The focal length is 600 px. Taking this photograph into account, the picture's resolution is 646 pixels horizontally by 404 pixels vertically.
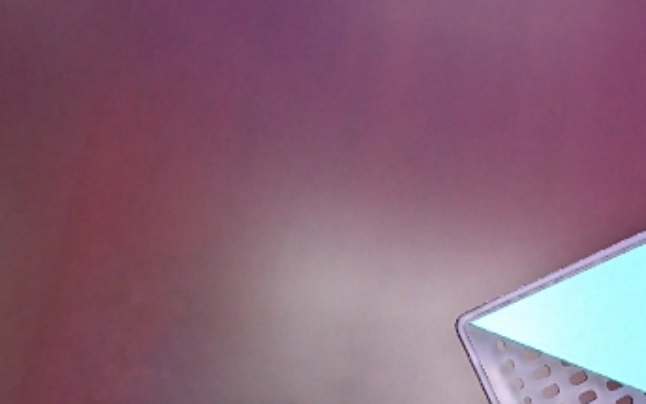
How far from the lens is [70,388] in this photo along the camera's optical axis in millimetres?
178

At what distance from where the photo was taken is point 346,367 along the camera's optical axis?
172 mm

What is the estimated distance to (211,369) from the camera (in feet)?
0.58

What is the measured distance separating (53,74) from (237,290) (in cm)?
8.9

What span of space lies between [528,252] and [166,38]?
132 mm

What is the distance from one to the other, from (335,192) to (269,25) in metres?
0.06

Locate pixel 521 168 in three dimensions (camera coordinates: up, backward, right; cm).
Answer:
(1.0, -18.5, 6.3)

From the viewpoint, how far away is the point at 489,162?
0.612 ft

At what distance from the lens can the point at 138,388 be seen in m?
0.18

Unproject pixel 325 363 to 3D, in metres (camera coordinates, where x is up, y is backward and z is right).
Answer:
(-0.048, -0.173, 0.001)

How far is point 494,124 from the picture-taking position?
7.48 inches

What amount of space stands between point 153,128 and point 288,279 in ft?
0.21

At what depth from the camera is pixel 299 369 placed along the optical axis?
173 millimetres

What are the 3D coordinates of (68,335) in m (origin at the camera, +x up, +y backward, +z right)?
(-0.040, -0.182, -0.072)

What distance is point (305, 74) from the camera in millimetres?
200

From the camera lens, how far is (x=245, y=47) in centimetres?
20.4
